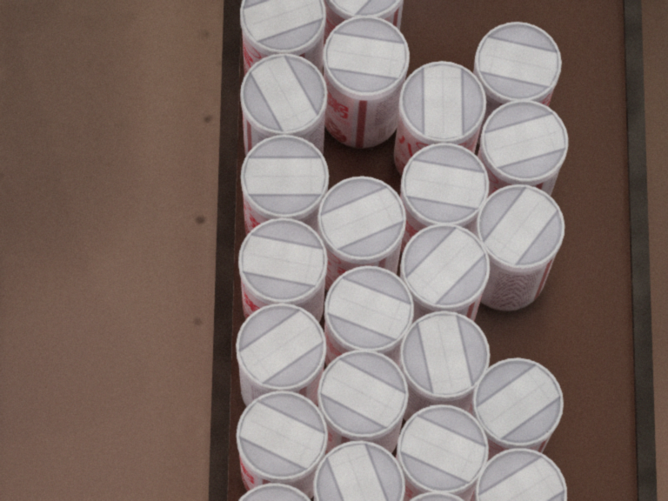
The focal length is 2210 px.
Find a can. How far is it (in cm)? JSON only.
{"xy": [284, 246], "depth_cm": 163.8}
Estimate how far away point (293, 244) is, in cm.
163.8
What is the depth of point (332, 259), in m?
1.664
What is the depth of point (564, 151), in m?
1.664
